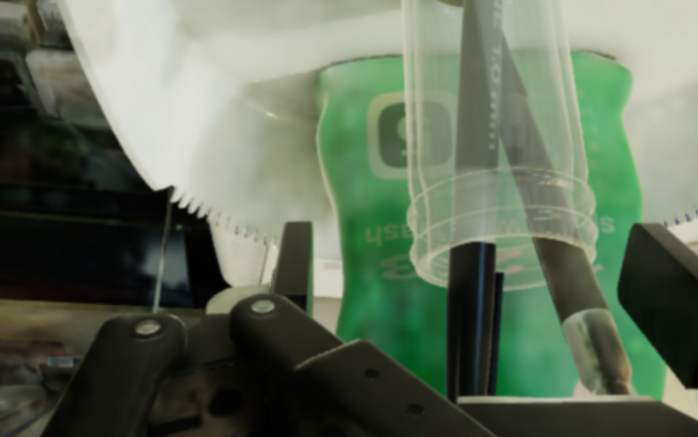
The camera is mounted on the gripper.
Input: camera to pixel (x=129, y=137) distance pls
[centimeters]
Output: 22.6 centimeters
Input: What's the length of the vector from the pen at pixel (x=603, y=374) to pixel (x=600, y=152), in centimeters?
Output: 11.9 centimeters
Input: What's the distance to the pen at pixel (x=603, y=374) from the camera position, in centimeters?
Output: 13.1 centimeters
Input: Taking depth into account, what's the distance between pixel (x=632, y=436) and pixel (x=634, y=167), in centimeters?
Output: 16.4 centimeters
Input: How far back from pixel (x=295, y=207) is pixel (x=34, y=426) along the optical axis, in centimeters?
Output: 62.8 centimeters
